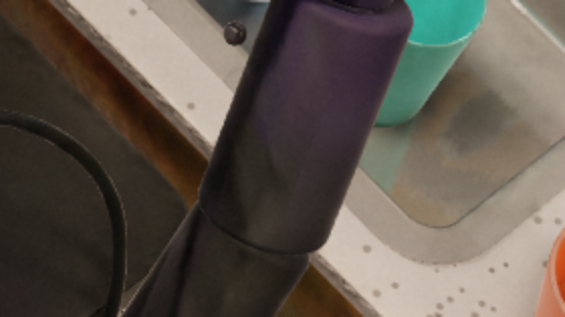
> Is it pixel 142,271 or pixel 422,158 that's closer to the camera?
pixel 142,271
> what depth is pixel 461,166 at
1.38 m
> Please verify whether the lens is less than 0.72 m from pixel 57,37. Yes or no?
no
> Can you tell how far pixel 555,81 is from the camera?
1.41 m
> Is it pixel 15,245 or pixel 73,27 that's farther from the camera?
pixel 73,27
